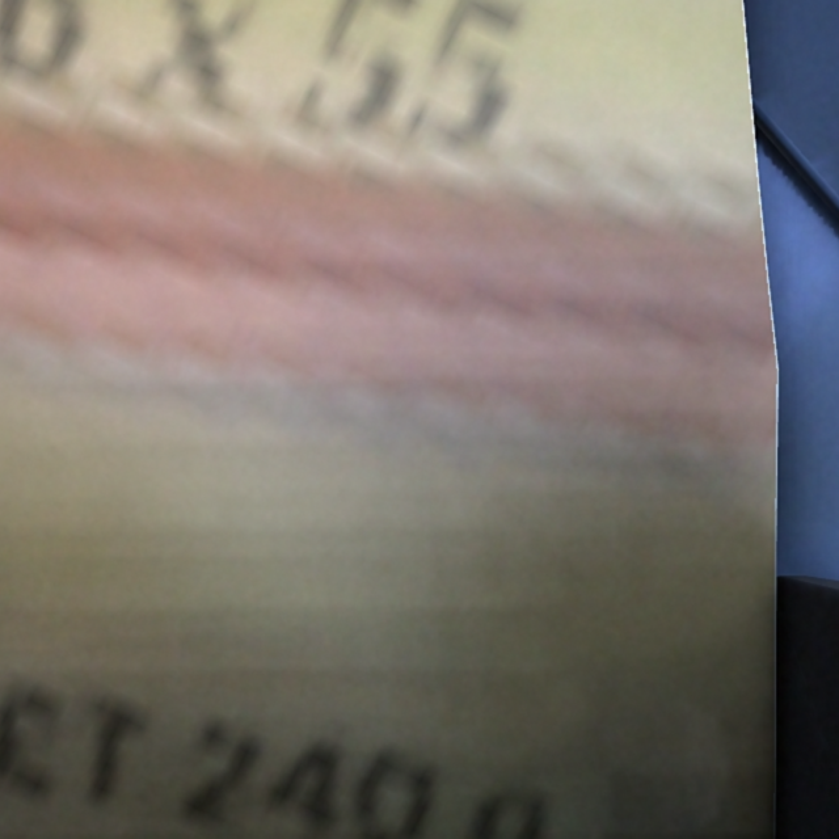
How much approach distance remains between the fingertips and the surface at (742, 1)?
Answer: 6mm
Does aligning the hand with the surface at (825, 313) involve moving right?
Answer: Yes
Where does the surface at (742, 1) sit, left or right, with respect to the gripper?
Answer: Right
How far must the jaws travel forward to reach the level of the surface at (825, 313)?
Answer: 8mm
